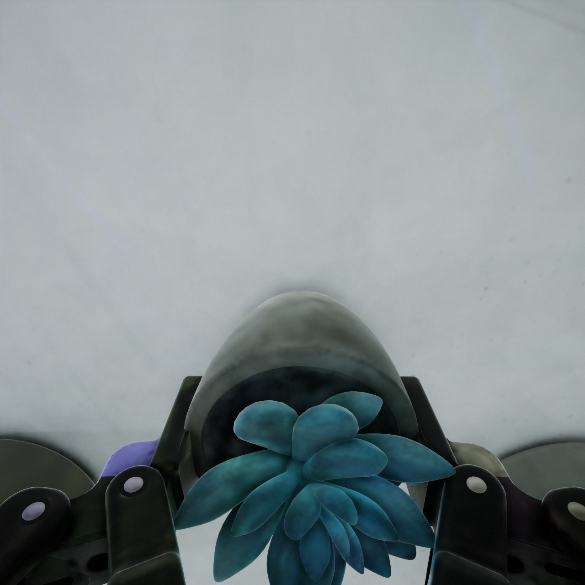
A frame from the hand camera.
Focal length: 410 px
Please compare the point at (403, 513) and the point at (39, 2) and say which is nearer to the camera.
point at (403, 513)

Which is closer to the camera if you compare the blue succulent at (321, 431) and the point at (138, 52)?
blue succulent at (321, 431)

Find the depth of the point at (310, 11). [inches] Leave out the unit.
4.9

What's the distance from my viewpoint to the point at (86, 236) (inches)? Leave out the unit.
6.0

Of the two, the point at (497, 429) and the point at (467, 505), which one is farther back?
point at (497, 429)

